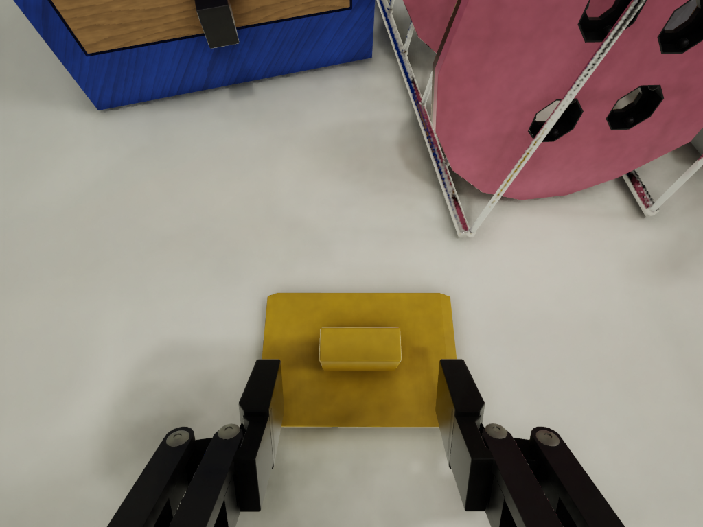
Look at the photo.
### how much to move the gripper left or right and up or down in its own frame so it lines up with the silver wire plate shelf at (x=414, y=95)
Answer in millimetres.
28mm to the right; 81mm up

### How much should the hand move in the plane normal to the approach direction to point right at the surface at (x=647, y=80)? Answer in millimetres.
96mm to the right; 82mm up

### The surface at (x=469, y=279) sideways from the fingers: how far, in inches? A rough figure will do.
2in to the right

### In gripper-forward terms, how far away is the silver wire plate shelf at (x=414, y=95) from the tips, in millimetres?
121mm

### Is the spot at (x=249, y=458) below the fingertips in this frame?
yes

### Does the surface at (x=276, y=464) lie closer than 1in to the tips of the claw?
no

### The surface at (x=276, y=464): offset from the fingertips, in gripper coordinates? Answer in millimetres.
27mm to the left; 39mm down; 14mm forward

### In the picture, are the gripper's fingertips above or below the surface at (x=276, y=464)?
above

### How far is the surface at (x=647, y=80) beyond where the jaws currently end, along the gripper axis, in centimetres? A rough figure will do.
6cm

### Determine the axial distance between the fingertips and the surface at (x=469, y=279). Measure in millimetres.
60mm

